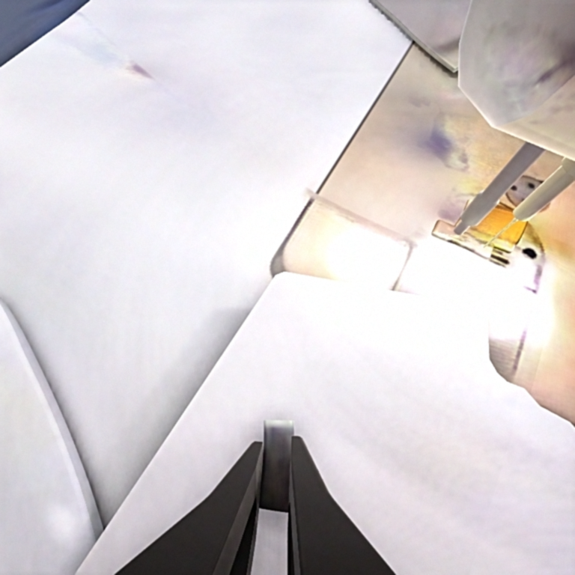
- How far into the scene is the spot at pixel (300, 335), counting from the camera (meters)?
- 0.135 meters, roughly.
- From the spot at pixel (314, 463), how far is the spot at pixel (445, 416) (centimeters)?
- I'd say 7.5 centimeters.
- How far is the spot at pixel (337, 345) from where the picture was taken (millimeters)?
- Its depth is about 135 millimeters.
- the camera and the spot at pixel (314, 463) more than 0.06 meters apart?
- Yes.
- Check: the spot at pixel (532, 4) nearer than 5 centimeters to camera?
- No.
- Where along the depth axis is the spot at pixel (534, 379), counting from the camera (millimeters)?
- 143 millimeters.
